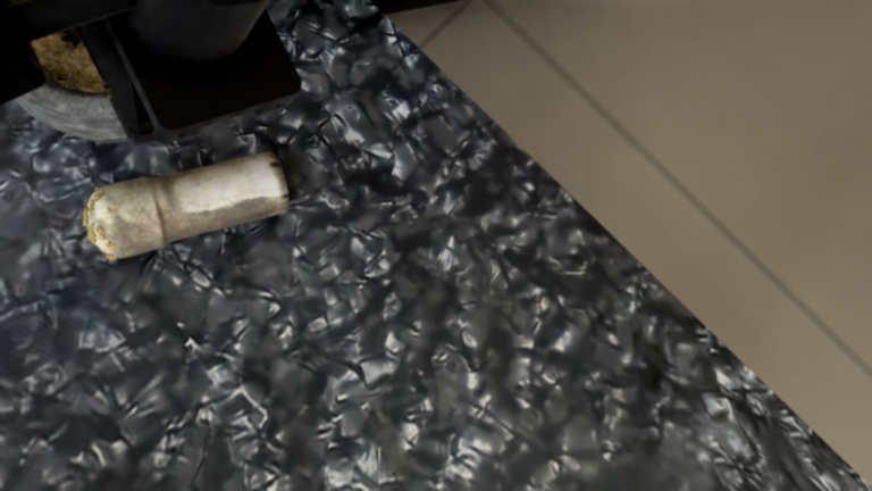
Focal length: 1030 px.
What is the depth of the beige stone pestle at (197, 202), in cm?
53.0
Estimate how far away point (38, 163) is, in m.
0.562
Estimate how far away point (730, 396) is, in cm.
63.3
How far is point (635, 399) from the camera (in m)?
0.617
